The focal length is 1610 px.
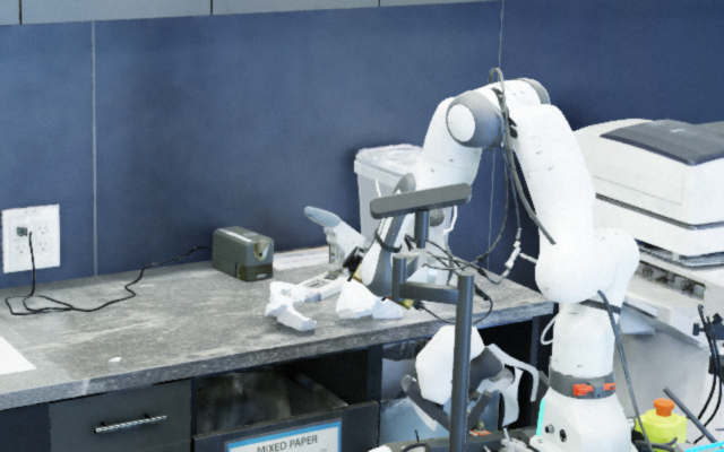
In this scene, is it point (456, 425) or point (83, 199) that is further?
point (83, 199)

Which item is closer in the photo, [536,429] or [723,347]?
[536,429]

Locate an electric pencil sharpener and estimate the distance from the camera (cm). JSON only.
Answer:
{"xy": [232, 245], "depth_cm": 383.3}

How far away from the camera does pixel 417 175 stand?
119.52 inches

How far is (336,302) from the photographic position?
145.09 inches

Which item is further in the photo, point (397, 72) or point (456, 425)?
point (397, 72)

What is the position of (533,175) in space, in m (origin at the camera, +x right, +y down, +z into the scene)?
(0.304, -0.089, 2.844)

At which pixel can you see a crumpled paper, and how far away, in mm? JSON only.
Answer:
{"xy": [291, 292], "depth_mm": 3498}

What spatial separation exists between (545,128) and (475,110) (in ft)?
0.421

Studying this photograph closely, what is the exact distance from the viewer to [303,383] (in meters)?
3.762

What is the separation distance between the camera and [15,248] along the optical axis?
3.684 m

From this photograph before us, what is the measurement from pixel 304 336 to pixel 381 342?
18.3 centimetres

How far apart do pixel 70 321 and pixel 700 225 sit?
4.893ft

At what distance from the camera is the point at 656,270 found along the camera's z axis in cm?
402.9

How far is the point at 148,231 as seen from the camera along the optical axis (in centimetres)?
386.7

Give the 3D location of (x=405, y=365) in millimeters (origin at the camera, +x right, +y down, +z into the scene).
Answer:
(111, 356, 4088)

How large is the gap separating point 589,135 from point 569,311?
1.286 metres

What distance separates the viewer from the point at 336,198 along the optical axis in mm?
4135

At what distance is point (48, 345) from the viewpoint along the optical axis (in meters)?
3.338
